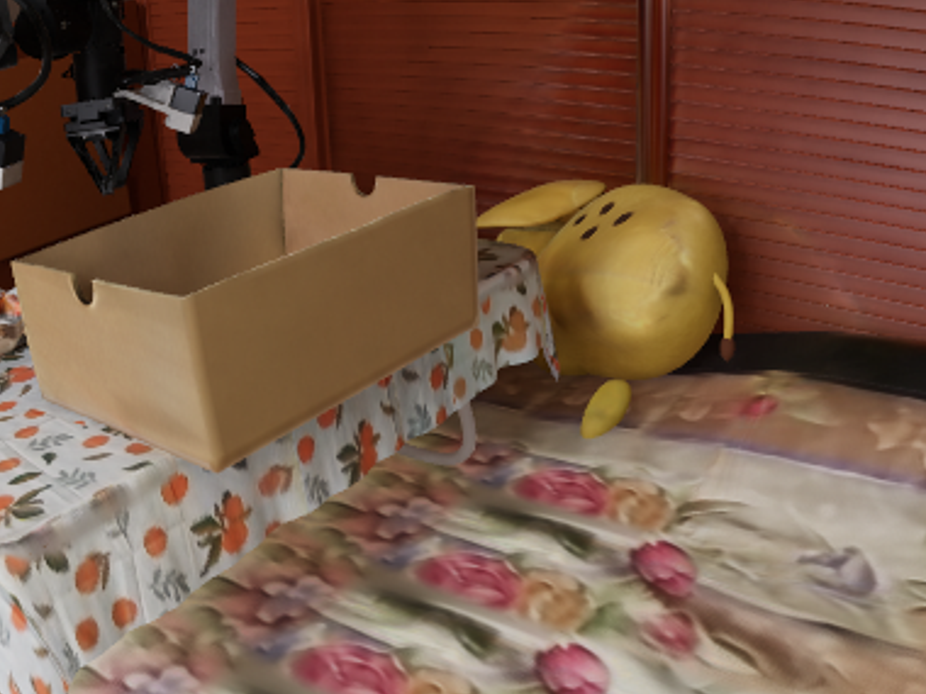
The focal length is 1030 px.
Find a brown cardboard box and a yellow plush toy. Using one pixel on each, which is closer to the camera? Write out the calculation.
Brown cardboard box: at (213, 303), depth ≈ 65.1 cm
Yellow plush toy: at (617, 286), depth ≈ 119.0 cm
Compare the depths: 65.1 < 119.0
Closer: brown cardboard box
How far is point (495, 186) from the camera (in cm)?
163.7
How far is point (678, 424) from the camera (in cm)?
125.4
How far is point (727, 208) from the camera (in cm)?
138.6
